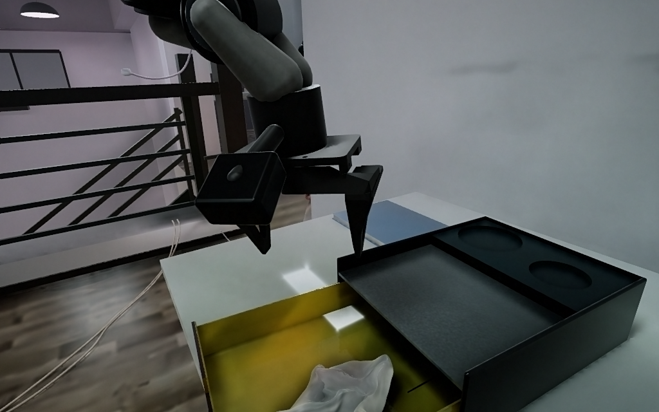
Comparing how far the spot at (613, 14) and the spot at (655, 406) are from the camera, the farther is the spot at (613, 14).
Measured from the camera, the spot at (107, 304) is 174.0 cm away.
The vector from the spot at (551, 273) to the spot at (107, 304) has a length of 196.0 cm.
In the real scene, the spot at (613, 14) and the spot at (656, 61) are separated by 8.8 cm, point to point.
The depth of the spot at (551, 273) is 38.5 cm.
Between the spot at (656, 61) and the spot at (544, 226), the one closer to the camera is the spot at (656, 61).
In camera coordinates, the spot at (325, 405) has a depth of 27.8 cm.
